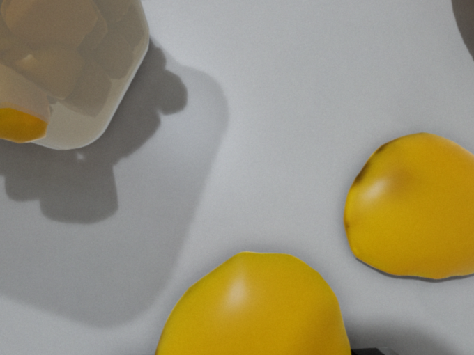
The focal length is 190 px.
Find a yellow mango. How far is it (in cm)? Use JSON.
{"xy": [419, 219], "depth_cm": 8.5}
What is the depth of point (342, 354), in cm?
6.7
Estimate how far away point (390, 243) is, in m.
0.088
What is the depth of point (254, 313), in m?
0.064
